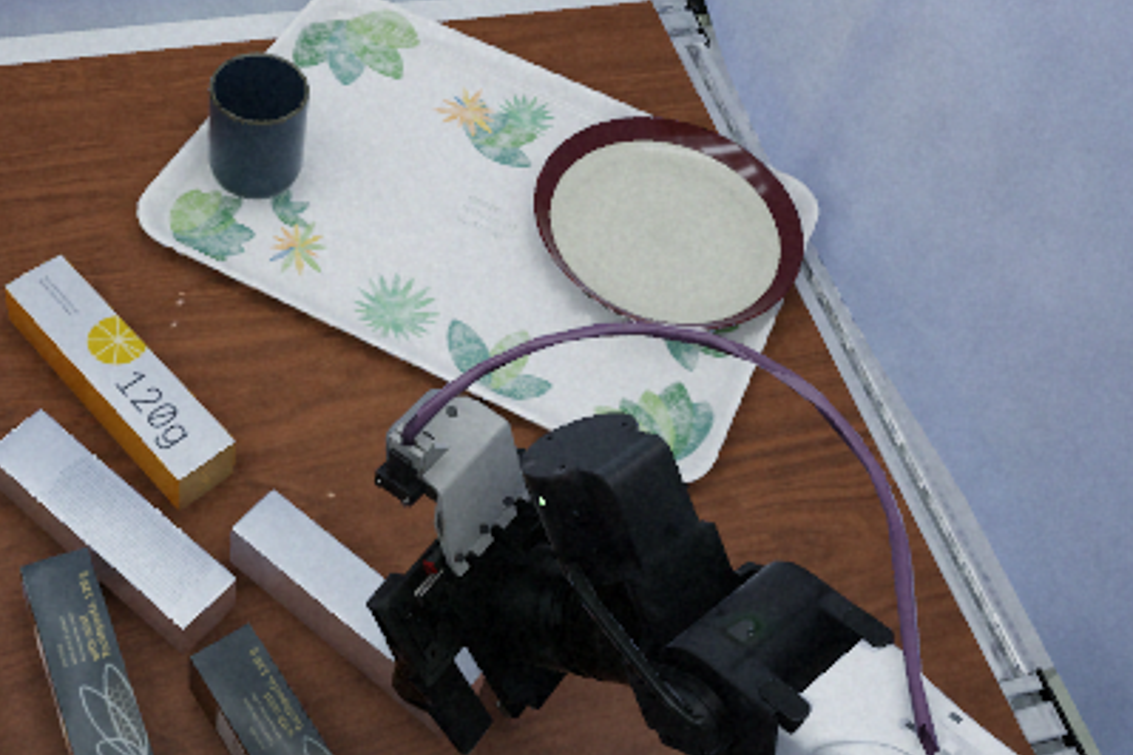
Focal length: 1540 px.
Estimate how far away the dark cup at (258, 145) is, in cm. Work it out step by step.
True span: about 10.6 cm
Opposite edges: (258, 51), (258, 197)
Span in the image = 197 - 51 = 146 px
Depth = focal length * true span / span in the image = 1540 * 10.6 / 146 = 111.8 cm
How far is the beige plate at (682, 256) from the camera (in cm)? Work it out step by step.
True span: about 20.3 cm
Opposite edges: (534, 201), (803, 243)
Span in the image = sqrt((803 - 534)^2 + (243 - 201)^2) = 272 px
Depth = focal length * true span / span in the image = 1540 * 20.3 / 272 = 114.9 cm
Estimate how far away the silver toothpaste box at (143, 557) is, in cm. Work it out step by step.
True span: about 17.3 cm
Opposite edges: (6, 435), (218, 624)
Span in the image = sqrt((218 - 6)^2 + (624 - 435)^2) = 284 px
Depth = focal length * true span / span in the image = 1540 * 17.3 / 284 = 93.8 cm
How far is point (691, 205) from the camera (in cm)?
117.8
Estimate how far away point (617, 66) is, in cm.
128.1
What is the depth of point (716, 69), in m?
1.322
